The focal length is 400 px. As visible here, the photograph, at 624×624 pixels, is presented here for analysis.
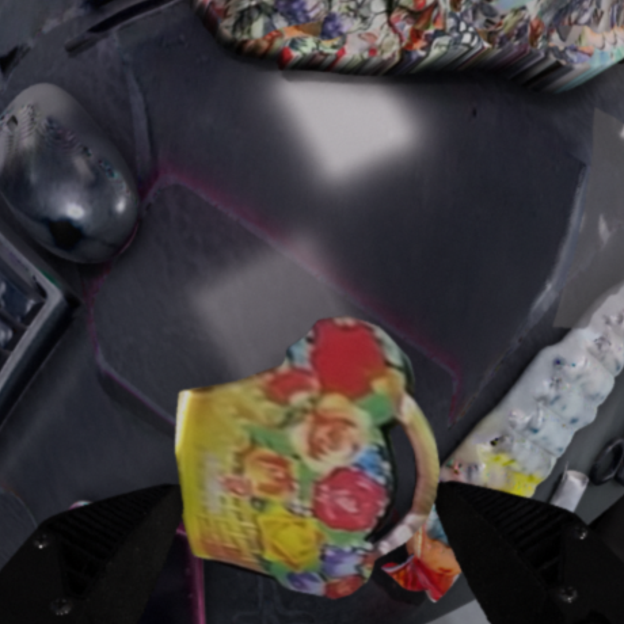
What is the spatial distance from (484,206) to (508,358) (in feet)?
0.263

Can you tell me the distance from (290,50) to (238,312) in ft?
0.407

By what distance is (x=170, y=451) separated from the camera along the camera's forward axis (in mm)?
190

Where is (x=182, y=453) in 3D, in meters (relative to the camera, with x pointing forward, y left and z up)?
(0.124, 0.043, -0.048)

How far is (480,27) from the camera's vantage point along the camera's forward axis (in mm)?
141

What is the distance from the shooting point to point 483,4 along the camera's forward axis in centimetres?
13.3

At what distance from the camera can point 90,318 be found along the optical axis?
0.584 feet

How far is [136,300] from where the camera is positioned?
0.586 ft

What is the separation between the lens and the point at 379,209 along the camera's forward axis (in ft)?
0.590

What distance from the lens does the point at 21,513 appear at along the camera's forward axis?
0.192 meters

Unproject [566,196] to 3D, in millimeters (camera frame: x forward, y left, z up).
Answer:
(185, -142, 62)

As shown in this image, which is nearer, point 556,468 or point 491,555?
point 491,555

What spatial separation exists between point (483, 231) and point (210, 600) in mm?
272

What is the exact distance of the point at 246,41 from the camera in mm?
154

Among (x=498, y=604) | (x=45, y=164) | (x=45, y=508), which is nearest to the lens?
(x=498, y=604)

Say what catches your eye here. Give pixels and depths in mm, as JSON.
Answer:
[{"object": "white thread spool", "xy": [564, 493], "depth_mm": 197}, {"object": "flowery yellow cutout", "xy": [273, 499], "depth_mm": 129}, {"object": "computer mouse", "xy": [52, 159], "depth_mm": 135}]

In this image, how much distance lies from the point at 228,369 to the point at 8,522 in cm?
20.6

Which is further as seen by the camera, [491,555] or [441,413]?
[441,413]
